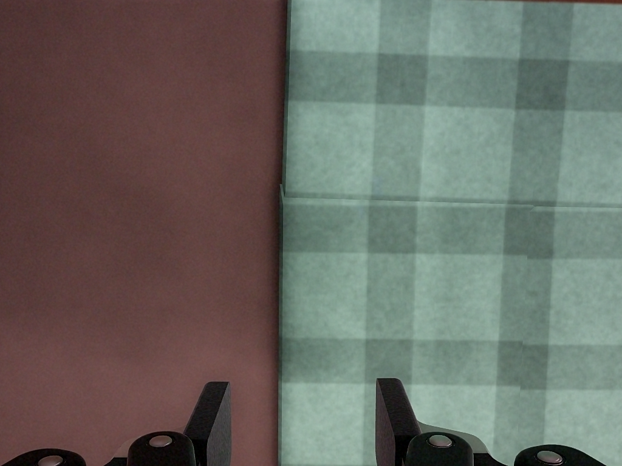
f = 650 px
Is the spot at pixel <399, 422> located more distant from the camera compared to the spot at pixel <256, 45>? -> No
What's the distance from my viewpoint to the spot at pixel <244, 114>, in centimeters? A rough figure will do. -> 19 centimeters.
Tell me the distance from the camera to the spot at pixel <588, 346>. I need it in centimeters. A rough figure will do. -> The camera is 19 centimeters from the spot at pixel <588, 346>.
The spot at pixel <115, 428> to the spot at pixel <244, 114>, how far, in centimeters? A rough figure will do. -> Just about 11 centimeters.
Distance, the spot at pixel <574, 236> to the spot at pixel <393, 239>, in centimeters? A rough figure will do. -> Around 5 centimeters, point to point.
